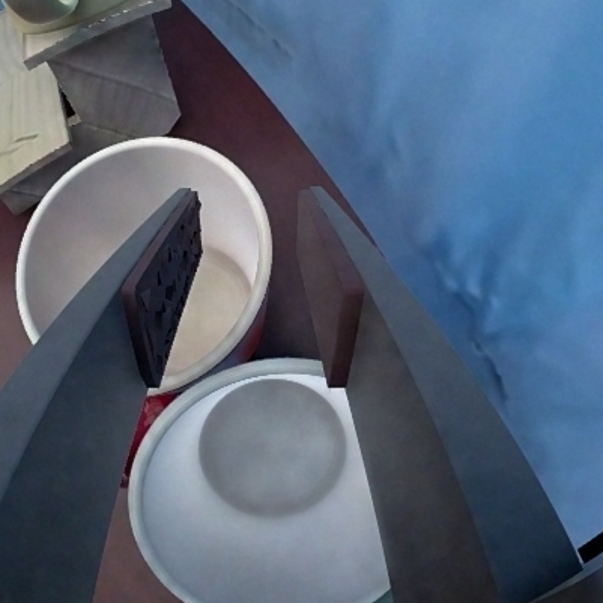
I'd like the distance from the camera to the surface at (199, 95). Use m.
Roughly 0.212 m.
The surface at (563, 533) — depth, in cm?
Estimated at 1.6 cm.
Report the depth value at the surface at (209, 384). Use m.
It's roughly 0.079 m from the lens.
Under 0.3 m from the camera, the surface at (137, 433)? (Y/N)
Y
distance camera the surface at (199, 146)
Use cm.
The camera is 9.5 cm from the surface at (199, 146).
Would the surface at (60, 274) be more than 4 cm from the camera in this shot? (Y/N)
Y
